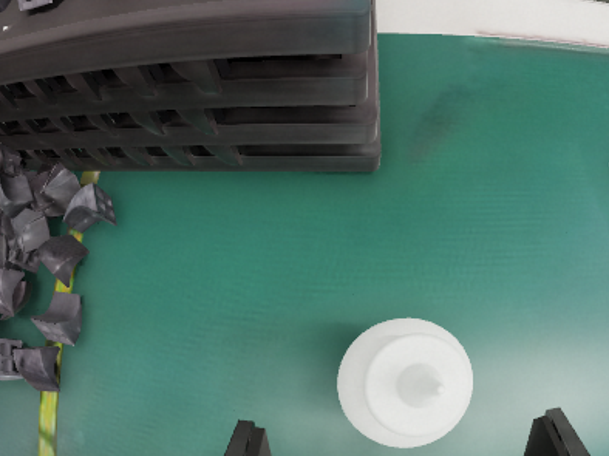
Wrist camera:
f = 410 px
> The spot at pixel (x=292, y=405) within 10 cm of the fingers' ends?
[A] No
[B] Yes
B
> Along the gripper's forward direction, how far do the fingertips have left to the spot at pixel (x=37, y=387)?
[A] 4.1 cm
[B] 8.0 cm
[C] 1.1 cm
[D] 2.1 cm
A
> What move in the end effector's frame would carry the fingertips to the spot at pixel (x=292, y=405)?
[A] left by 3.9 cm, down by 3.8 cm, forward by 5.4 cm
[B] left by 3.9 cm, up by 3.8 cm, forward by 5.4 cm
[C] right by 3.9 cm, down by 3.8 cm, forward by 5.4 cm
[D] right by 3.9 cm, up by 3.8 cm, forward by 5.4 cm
A
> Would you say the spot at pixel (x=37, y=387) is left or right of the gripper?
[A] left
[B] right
A
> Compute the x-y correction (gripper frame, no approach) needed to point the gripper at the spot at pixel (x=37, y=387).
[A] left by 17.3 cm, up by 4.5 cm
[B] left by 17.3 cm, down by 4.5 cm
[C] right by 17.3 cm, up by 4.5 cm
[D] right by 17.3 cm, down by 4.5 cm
B
